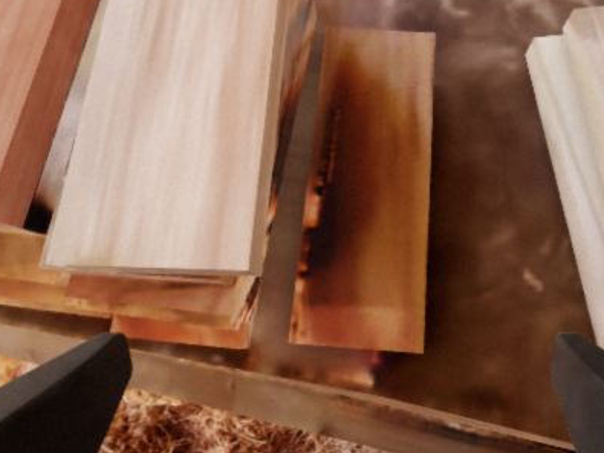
sensor-to-surface at (250, 227) distance	17.2 cm
the surface at (224, 77) z distance from camera	18.7 cm
Distance (the surface at (251, 306), the orange-brown plank at pixel (369, 259))	6.8 cm
depth separation the surface at (236, 9) to the orange-brown plank at pixel (369, 259)	6.6 cm
viewer distance to the surface at (251, 306)	25.9 cm
true distance the surface at (327, 68) to the surface at (224, 77)	12.0 cm
